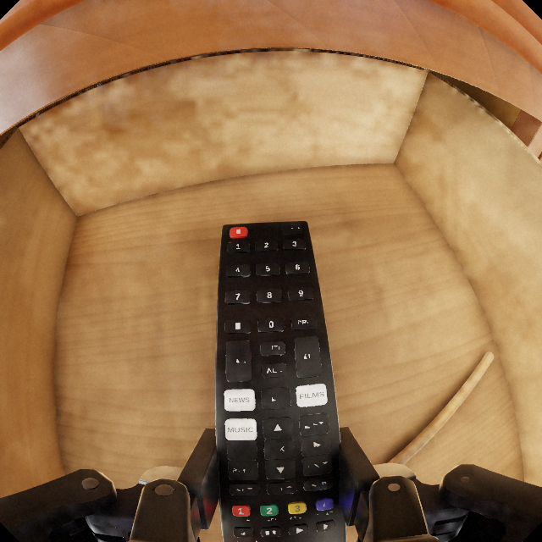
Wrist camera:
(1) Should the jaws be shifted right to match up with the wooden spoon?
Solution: Yes.
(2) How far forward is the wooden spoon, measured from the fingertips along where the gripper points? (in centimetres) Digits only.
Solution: 2.4
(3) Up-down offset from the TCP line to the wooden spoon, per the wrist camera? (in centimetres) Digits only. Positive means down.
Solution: +1.8
